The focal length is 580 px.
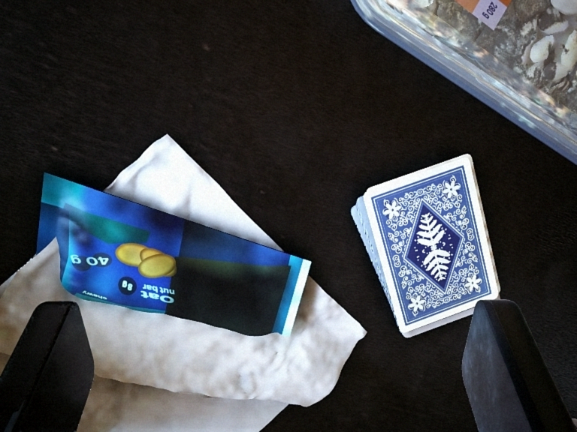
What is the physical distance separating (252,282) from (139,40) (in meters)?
0.137

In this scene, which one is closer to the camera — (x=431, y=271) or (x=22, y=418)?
(x=22, y=418)

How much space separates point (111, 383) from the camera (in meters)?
0.328

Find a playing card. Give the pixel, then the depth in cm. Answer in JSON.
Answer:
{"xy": [495, 275], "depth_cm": 34.2}

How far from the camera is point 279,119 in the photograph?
31.2 cm

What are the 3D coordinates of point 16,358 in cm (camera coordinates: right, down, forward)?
(-4.5, 2.4, 9.7)

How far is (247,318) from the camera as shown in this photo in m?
0.316

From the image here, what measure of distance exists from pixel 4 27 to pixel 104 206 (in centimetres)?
9.7

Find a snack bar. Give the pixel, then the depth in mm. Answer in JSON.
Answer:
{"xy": [174, 259], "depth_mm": 301}

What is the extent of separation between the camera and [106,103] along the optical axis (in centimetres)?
29.4

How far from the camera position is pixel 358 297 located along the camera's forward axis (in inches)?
13.57

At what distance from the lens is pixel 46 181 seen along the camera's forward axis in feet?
0.942

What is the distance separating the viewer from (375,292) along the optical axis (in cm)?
34.6

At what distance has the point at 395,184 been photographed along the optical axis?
0.316m

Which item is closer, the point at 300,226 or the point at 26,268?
the point at 26,268

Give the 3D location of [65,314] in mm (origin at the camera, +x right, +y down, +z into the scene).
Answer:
(-41, 18, 106)

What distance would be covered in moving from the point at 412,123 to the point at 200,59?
12.1 centimetres

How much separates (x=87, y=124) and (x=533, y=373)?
256 mm

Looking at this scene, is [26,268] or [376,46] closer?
[26,268]
